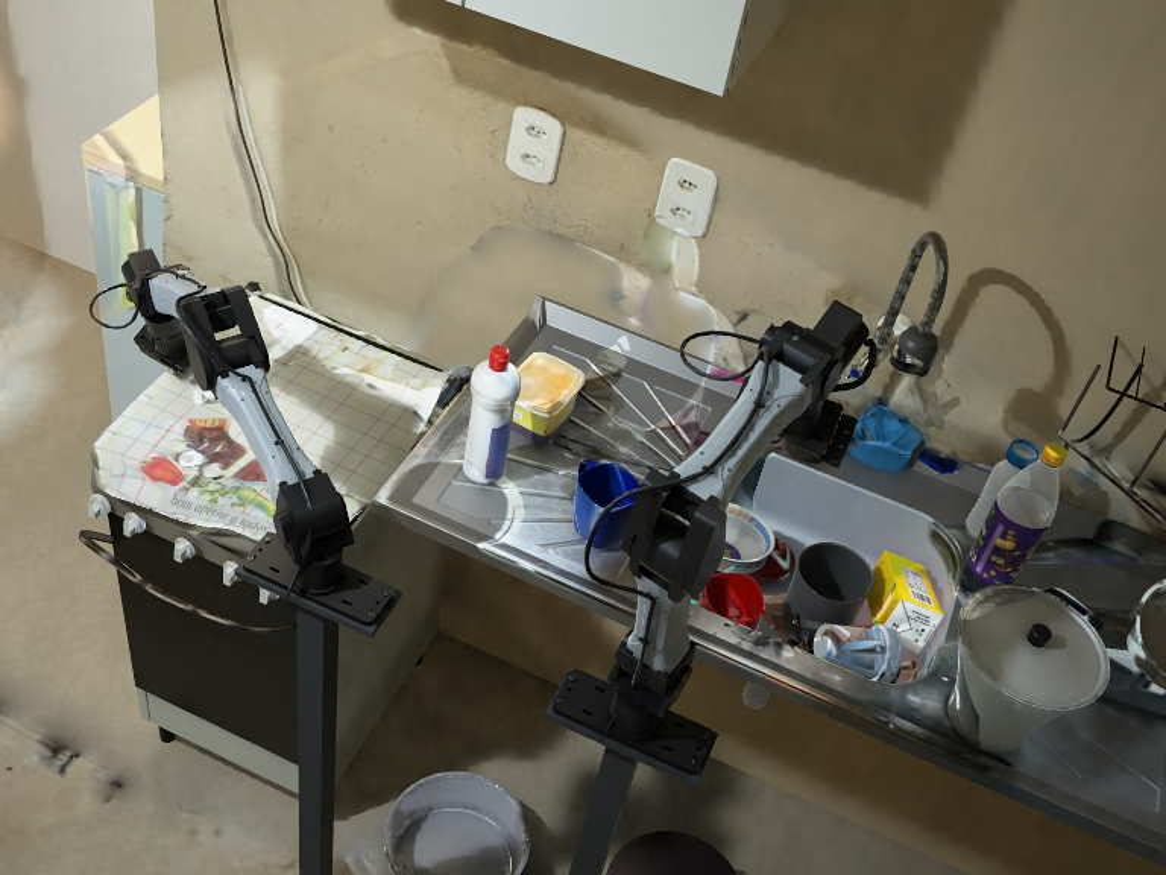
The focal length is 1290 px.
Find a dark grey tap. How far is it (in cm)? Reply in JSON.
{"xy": [911, 351], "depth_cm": 173.3}
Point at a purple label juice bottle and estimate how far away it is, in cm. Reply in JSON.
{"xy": [1037, 491], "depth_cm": 175.9}
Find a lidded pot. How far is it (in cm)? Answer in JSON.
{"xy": [1030, 623], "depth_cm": 164.5}
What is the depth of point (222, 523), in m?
1.957
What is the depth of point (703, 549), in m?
1.296
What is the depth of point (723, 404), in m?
2.125
